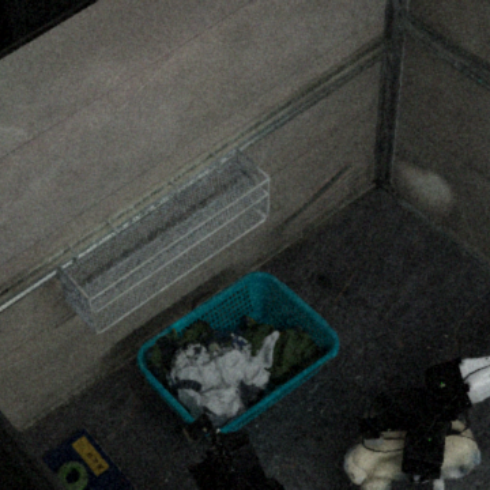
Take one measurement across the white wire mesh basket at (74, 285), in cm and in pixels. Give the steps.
True size ≈ 45.9 cm
Edge pixels: (70, 306), (266, 173)
Apparent size = sqrt((266 - 70)^2 + (306 - 173)^2) = 237 px
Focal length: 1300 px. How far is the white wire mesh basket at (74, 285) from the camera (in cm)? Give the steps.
Distance from the camera = focal length * true size / apparent size = 1300 * 45.9 / 237 = 251.8 cm
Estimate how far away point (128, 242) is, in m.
2.465
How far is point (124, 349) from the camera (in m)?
2.777
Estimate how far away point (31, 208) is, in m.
2.291
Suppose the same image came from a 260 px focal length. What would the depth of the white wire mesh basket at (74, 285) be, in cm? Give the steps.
Distance from the camera = focal length * true size / apparent size = 260 * 45.9 / 237 = 50.4 cm
